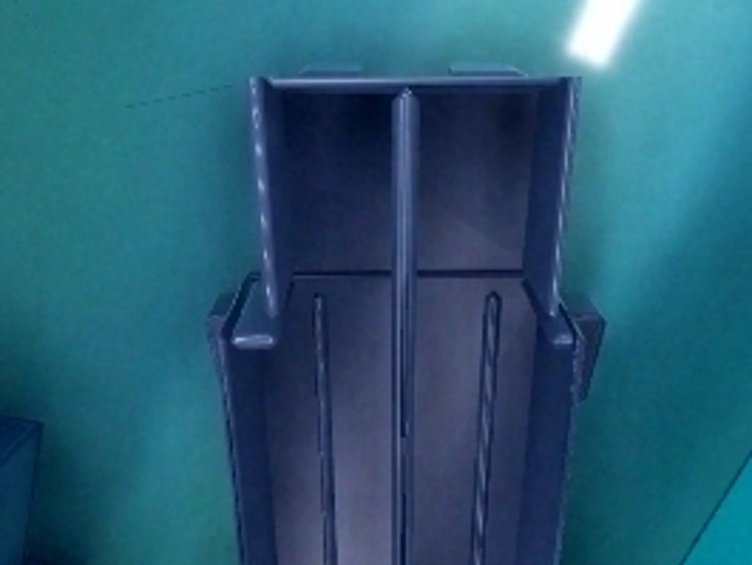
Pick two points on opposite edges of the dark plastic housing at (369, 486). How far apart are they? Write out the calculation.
Real span ≈ 4.4 cm
Edges: (230, 486), (567, 486)
Apparent span = 567 − 230 = 337 px
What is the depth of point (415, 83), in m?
0.107
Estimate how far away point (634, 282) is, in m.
0.140
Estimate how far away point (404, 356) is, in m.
0.119
